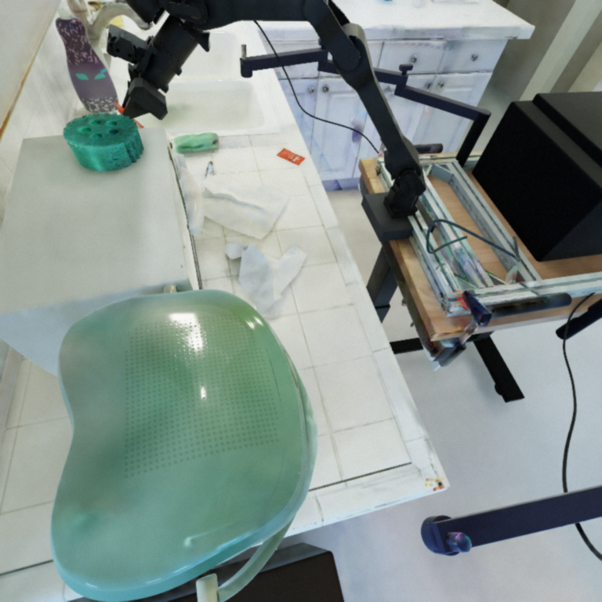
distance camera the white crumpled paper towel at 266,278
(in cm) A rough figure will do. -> 65cm
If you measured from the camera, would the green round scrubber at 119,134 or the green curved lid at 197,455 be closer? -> The green curved lid
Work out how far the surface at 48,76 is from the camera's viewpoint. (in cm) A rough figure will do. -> 84cm
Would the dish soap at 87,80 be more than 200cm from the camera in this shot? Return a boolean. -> False
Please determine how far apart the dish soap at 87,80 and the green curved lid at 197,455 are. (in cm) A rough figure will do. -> 107cm
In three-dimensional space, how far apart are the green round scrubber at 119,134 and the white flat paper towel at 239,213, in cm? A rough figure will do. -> 29cm
